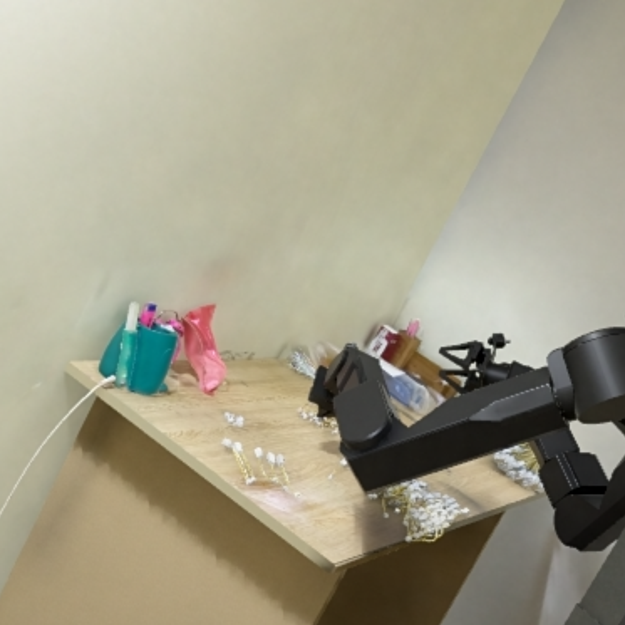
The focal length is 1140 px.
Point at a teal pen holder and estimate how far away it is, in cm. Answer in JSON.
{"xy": [149, 367], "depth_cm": 198.4}
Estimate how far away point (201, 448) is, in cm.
190.3
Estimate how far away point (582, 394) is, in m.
1.617
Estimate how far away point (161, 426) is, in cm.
190.6
